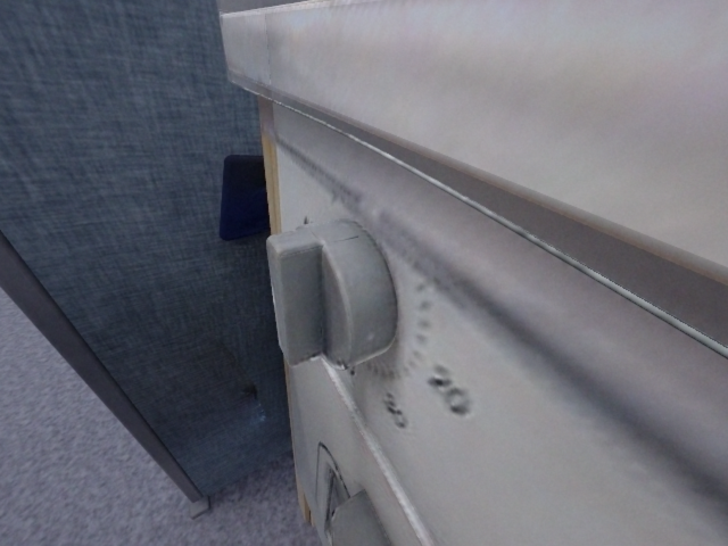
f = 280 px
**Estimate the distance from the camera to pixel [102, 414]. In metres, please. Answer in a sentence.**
The camera's distance to pixel [102, 414] comes out to 0.571 meters.

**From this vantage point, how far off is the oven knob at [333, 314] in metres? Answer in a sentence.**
The distance from the camera to the oven knob at [333, 314] is 0.066 meters.

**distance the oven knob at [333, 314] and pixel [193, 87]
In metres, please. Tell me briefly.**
Straight-line distance, the oven knob at [333, 314] to pixel [193, 87]: 0.194 meters.

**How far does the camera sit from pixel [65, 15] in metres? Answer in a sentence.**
Pixel [65, 15] has a depth from the camera of 0.135 meters.

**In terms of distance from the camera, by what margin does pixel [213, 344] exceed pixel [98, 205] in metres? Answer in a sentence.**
Relative to the camera, pixel [213, 344] is deeper than pixel [98, 205] by 0.115 meters.

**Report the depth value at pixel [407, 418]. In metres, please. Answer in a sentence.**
Relative to the camera, pixel [407, 418] sits at a depth of 0.076 meters.

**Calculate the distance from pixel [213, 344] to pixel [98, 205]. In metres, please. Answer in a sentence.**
distance from pixel [213, 344] to pixel [98, 205] is roughly 0.167 meters

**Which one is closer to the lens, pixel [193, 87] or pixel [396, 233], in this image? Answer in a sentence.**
Weighing pixel [193, 87] against pixel [396, 233] for camera distance, the nearer is pixel [396, 233].

